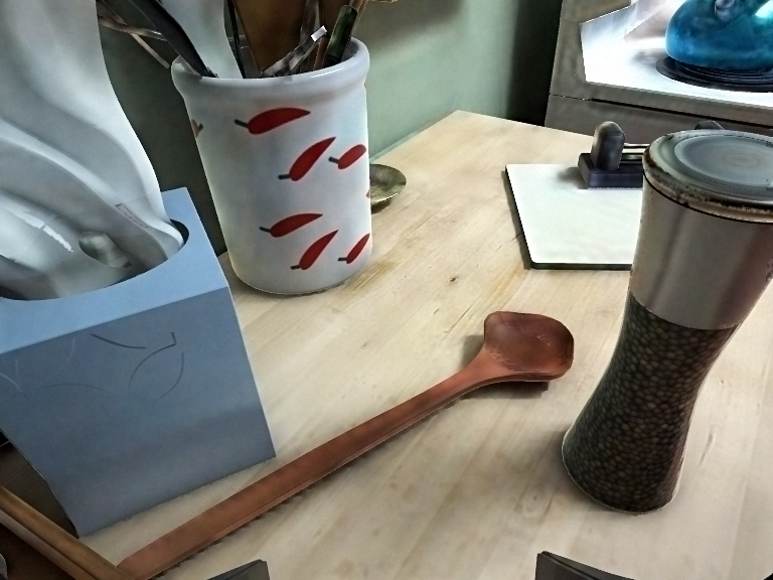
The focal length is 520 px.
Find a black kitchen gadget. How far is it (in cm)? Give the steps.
Position in the image: (618, 167)
Endpoints: (608, 187), (617, 125)
Apparent span = √((617 − 608)² + (187 − 125)²) = 63 px
Real span ≈ 6.3 cm
Distance from the camera = focal length × real span ÷ apparent span = 520 × 6.3 ÷ 63 = 52.0 cm
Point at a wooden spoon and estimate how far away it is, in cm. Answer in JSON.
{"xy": [505, 352], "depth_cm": 36.6}
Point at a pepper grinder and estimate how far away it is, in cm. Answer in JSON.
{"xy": [634, 390], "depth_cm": 24.8}
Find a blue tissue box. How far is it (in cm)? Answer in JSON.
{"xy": [101, 385], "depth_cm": 23.6}
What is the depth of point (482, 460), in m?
0.31
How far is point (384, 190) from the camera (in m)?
0.57
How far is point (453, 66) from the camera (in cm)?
75.4
